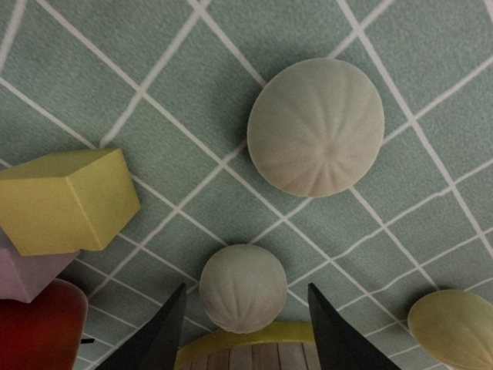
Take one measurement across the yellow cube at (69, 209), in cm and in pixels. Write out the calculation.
Real size ≈ 4.6 cm
Endpoints: (65, 151), (73, 252)
Size in pixels = √((73 − 65)² + (252 − 151)²) = 101 px
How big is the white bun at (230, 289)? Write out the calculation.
Real size ≈ 4.8 cm
Endpoints: (198, 289), (287, 289)
Size in pixels = 287 − 198 = 89 px
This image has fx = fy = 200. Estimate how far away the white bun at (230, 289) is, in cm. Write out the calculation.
Depth = focal length × real size / size in pixels = 200 × 4.8 / 89 = 10.8 cm
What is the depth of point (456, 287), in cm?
14.2
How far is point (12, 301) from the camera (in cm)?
9.8
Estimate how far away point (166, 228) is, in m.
0.118
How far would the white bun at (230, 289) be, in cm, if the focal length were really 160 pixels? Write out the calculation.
Depth = focal length × real size / size in pixels = 160 × 4.8 / 89 = 8.6 cm
